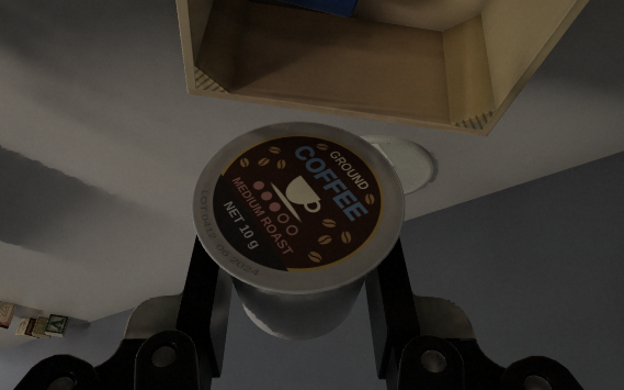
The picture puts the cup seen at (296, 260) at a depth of 10.3 cm.
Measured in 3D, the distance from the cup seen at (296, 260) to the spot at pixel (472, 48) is 15.9 cm.
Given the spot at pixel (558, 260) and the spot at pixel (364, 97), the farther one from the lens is the spot at pixel (558, 260).
